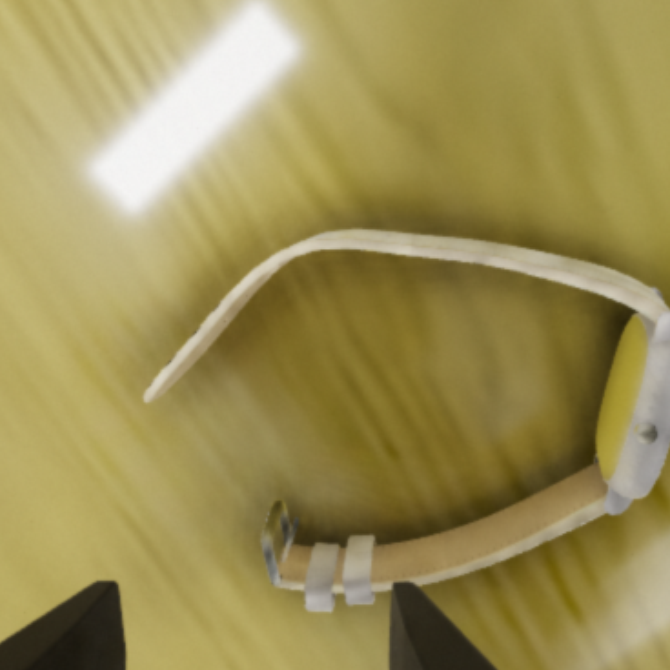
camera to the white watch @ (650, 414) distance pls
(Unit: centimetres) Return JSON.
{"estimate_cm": 13.8}
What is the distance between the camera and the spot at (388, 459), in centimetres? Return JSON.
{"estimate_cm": 17.4}
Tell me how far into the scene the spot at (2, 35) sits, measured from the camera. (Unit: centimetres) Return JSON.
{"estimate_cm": 14.8}
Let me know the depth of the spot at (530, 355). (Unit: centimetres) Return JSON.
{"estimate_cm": 16.7}
